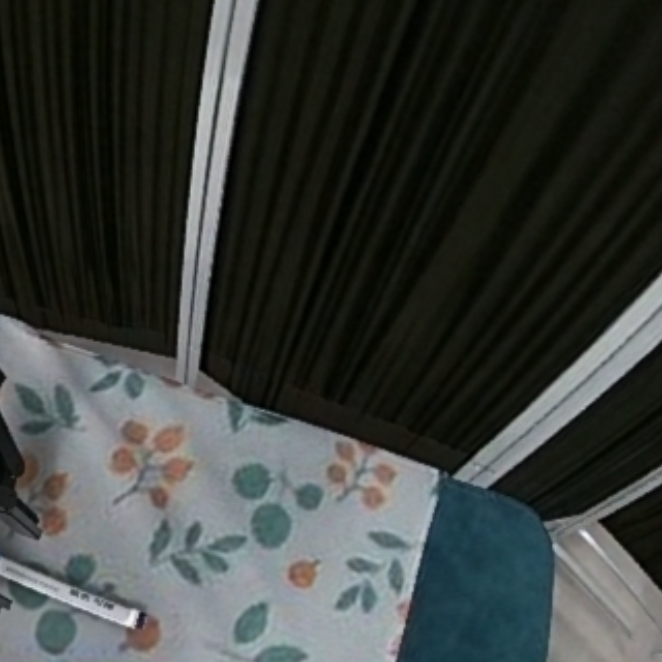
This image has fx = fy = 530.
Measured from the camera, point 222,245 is 758 millimeters away.
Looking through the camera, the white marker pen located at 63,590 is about 293 millimeters away.
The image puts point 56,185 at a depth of 703 millimeters.
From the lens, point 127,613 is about 297 millimeters away.
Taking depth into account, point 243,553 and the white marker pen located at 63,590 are 137 millimeters apart.
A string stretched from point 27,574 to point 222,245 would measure 550 millimeters.
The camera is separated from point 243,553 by 363 millimeters.
